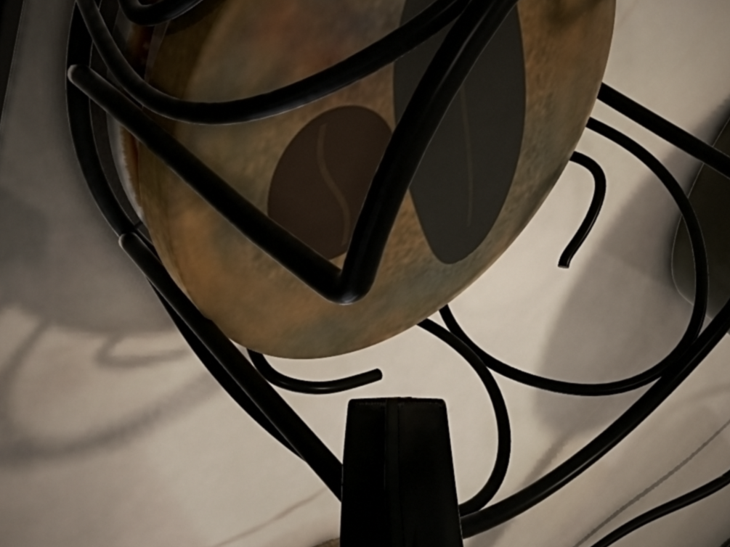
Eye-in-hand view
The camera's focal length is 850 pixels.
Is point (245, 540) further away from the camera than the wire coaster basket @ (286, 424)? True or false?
True.
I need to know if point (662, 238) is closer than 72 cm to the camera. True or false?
True.
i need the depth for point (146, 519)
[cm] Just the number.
22.8
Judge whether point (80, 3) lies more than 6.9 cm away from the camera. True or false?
True.
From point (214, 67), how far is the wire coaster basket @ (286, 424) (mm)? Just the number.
52
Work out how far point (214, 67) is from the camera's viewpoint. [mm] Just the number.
114
